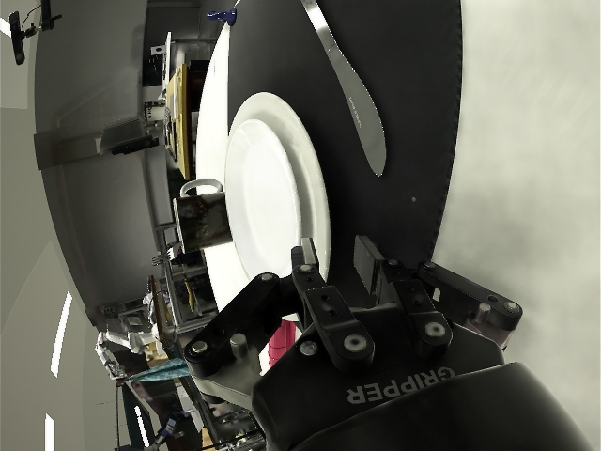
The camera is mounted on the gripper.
Left of the end effector or right of it, where's the silver knife? Answer in a sentence.
For the silver knife, it's right.
Please tell me if, in the camera image, the end effector must shift up or down to be aimed at the blue clamp. Tell me briefly.
Direction: up.
For alignment with the silver knife, how much vertical motion in the tool frame does the gripper need? Tell me briefly.
Roughly 110 millimetres up.
hand lined up w/ the small white plate at (265, 241) to within 39 millimetres? Yes or no?
no
Camera distance of the small white plate at (265, 241)? Answer in a sentence.
The camera is 296 millimetres from the small white plate at (265, 241).
State the distance between the gripper fingertips and the surface at (290, 243). Tell me briefly.
About 81 millimetres.
